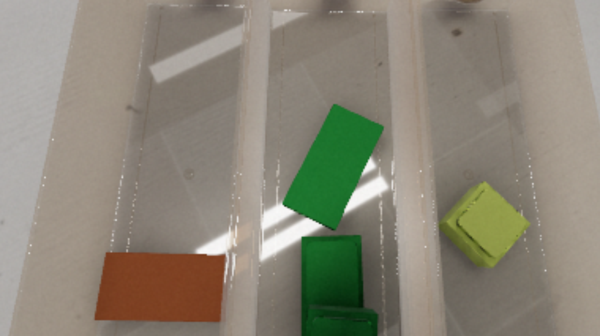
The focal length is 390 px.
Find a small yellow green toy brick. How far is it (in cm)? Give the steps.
Position in the image: (491, 227)
Endpoints: (461, 249), (506, 200)
Apparent size = √((506 − 461)² + (249 − 200)²) = 67 px
True size ≈ 3.5 cm
Depth = focal length × true size / apparent size = 390 × 3.5 / 67 = 20.4 cm
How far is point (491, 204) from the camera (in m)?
0.202
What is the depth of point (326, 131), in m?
0.220
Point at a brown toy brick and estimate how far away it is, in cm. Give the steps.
Position in the image: (138, 297)
Endpoints: (159, 321), (160, 254)
Apparent size = √((160 − 159)² + (321 − 254)²) = 67 px
True size ≈ 3.2 cm
Depth = focal length × true size / apparent size = 390 × 3.2 / 67 = 18.6 cm
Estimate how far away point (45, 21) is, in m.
0.252
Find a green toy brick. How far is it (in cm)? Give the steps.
Position in the image: (349, 149)
Endpoints: (308, 218), (359, 115)
Apparent size = √((359 − 308)² + (218 − 115)²) = 115 px
True size ≈ 6.4 cm
Depth = focal length × true size / apparent size = 390 × 6.4 / 115 = 21.7 cm
